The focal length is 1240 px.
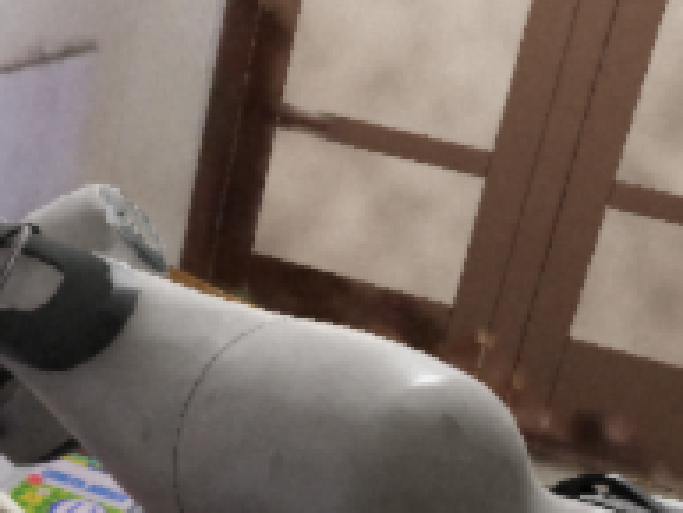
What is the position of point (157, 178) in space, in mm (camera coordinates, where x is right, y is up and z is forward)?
(-339, 142, 2230)

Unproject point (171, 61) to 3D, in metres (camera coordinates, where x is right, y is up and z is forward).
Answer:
(-0.304, 0.344, 2.168)

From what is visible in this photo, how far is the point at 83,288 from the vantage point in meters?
0.527

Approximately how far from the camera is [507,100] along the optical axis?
2.053m

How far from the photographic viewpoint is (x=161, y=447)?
48.9cm

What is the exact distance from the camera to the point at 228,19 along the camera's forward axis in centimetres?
210.3

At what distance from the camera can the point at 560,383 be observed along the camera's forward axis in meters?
2.154

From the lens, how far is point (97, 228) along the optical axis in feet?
2.401

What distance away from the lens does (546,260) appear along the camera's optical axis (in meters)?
2.106

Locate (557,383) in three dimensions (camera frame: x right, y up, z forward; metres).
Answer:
(0.354, -0.215, 2.156)

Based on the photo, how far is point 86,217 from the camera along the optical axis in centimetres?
73.6

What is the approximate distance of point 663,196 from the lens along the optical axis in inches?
80.36
